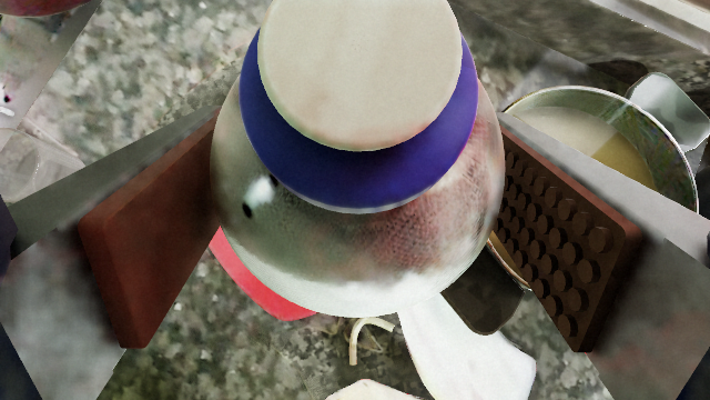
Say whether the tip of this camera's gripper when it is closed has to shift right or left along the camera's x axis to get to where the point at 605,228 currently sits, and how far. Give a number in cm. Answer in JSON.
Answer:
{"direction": "right", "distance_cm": 3.1}

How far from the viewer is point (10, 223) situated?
3.5 centimetres

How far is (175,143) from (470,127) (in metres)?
0.050

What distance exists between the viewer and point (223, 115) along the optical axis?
61mm

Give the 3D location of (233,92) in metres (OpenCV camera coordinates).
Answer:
(-0.020, -0.018, 0.061)

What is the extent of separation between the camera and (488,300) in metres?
0.322

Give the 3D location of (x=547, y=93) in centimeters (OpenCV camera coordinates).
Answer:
(18.2, -10.0, 34.9)

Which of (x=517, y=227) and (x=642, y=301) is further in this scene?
(x=517, y=227)

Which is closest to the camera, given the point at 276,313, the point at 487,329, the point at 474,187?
the point at 474,187

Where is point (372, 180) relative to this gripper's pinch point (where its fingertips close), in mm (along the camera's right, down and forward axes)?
(2, 12, -62)

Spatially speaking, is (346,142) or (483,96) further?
(483,96)

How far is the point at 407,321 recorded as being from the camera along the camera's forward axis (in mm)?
327

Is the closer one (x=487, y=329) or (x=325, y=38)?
(x=325, y=38)

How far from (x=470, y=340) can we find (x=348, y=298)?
13.44 inches

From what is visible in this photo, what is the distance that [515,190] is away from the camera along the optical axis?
0.224 feet

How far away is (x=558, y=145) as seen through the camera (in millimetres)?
68

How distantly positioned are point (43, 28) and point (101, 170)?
55.4 centimetres

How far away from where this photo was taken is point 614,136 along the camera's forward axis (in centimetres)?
37.4

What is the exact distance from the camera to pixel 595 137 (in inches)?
14.68

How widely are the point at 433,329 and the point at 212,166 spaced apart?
32.0 cm

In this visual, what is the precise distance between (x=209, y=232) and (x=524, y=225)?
0.059m

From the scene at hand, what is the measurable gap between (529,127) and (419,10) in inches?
2.20

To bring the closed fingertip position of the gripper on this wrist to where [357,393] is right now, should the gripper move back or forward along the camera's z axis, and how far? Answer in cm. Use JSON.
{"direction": "forward", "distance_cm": 21.8}

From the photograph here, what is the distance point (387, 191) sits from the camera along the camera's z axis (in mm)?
37

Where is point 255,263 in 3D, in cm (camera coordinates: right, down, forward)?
(-1.8, 1.1, 6.5)

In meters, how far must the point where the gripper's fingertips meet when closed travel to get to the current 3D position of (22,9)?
0.489

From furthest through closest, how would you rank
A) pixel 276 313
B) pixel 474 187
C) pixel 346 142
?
pixel 276 313 → pixel 474 187 → pixel 346 142
